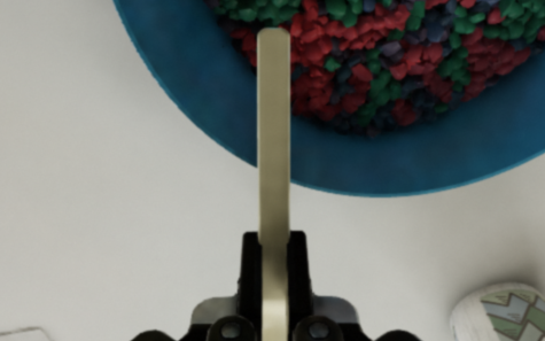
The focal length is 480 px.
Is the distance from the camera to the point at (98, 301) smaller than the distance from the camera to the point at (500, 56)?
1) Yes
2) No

2

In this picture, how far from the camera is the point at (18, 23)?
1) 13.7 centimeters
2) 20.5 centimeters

2

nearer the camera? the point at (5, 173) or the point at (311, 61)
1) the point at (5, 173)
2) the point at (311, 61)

2

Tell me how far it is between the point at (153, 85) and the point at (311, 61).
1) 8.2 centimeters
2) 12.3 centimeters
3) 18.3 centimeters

1

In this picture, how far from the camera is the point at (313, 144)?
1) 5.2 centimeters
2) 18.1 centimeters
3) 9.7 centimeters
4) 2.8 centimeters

2

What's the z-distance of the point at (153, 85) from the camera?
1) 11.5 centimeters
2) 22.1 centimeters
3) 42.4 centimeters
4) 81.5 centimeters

2

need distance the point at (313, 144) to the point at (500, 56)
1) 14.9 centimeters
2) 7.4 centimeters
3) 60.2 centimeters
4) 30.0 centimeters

2

